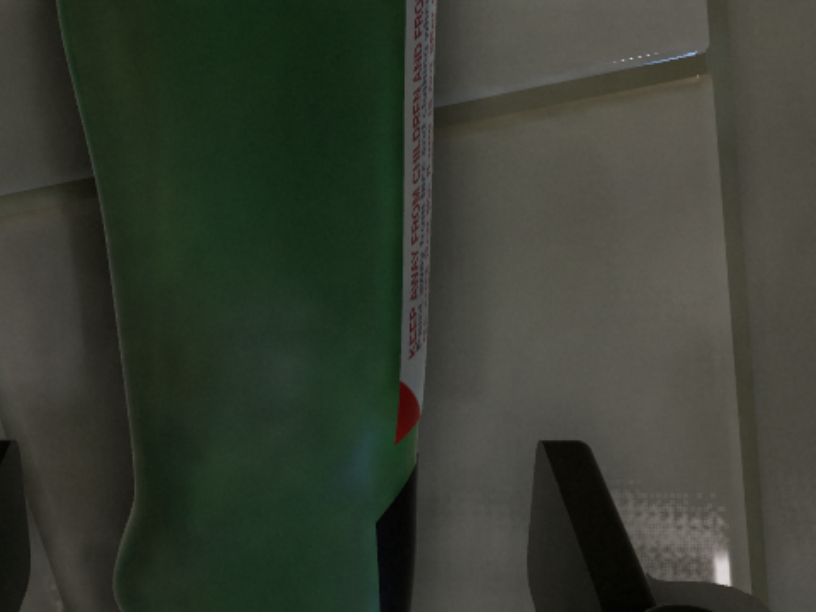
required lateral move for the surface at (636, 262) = right
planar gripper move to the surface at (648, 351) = right 0.053 metres and up 0.012 metres
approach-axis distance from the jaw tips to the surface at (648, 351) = 0.014 metres
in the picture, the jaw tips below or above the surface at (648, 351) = below
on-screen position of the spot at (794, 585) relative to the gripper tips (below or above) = below
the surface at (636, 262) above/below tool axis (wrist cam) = up 0.026 metres
